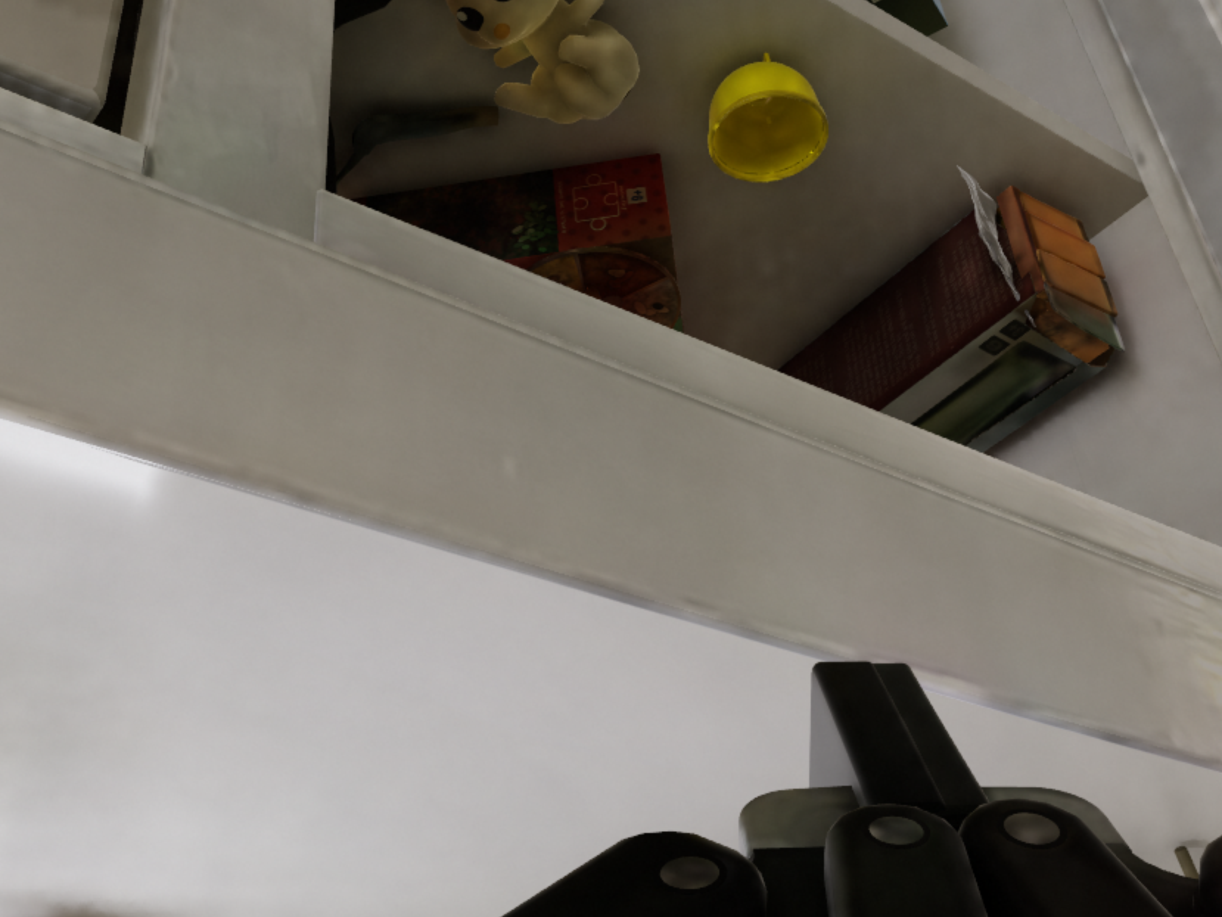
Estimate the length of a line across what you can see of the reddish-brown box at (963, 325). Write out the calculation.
Actual size ≈ 11.4 cm
Edges: (899, 269), (1052, 404)
Apparent size = sqrt((1052 - 899)^2 + (404 - 269)^2) = 204 px
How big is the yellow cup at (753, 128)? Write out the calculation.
Actual size ≈ 5.7 cm
Edges: (710, 154), (814, 93)
Apparent size = sqrt((814 - 710)^2 + (154 - 93)^2) = 121 px
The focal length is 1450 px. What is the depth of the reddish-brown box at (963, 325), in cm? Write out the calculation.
Distance from the camera = focal length * actual size / apparent size = 1450 * 11.4 / 204 = 81.0 cm
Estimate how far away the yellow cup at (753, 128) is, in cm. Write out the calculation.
Distance from the camera = focal length * actual size / apparent size = 1450 * 5.7 / 121 = 68.3 cm
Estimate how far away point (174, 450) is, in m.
0.261
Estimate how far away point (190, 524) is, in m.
0.277
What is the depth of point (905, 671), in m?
0.164
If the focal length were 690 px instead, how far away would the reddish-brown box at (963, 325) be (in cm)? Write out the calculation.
Distance from the camera = focal length * actual size / apparent size = 690 * 11.4 / 204 = 38.6 cm
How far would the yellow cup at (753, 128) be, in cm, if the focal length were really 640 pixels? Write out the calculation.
Distance from the camera = focal length * actual size / apparent size = 640 * 5.7 / 121 = 30.1 cm
